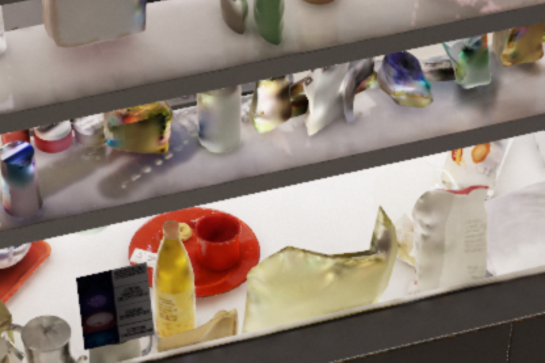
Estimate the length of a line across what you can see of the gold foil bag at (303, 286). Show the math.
Actual size ~ 30.6 cm
Edge pixels: (244, 313), (397, 245)
Apparent size = sqrt((397 - 244)**2 + (313 - 245)**2) = 167 px
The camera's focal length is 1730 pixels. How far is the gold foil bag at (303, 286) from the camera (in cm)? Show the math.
Distance from the camera = focal length * actual size / apparent size = 1730 * 30.6 / 167 = 317.0 cm
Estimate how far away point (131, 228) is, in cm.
352.3
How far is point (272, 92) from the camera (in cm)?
289.4
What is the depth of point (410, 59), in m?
2.97
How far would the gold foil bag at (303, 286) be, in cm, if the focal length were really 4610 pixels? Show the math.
Distance from the camera = focal length * actual size / apparent size = 4610 * 30.6 / 167 = 844.7 cm
